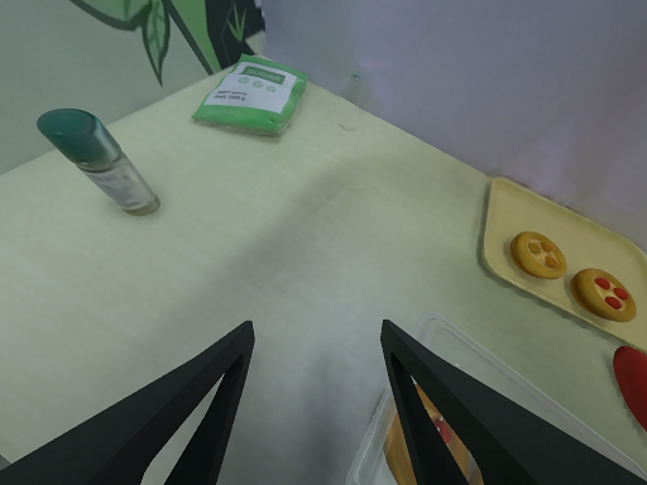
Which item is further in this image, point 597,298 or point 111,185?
point 597,298

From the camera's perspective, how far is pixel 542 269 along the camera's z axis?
0.259 metres

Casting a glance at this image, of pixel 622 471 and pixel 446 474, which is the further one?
pixel 446 474

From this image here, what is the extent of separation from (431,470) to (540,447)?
1.83 inches

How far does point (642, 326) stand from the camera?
283 millimetres

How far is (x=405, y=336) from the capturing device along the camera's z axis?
3.15 inches

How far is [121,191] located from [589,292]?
56.5 cm

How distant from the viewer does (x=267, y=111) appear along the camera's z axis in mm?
307

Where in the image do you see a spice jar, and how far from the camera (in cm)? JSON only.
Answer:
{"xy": [111, 179], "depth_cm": 17.9}

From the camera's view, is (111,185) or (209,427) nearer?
(209,427)

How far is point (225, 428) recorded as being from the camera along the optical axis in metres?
0.074

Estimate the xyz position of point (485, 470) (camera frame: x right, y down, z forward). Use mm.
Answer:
(34, 47, 41)

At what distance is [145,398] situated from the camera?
0.159ft

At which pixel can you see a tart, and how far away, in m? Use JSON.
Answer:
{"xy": [600, 296], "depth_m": 0.261}

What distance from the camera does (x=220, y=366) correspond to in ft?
0.228

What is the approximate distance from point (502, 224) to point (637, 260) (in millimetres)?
263

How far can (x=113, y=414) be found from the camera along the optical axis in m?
0.044

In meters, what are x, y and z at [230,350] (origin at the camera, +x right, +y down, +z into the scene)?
(-0.036, 0.042, 0.076)
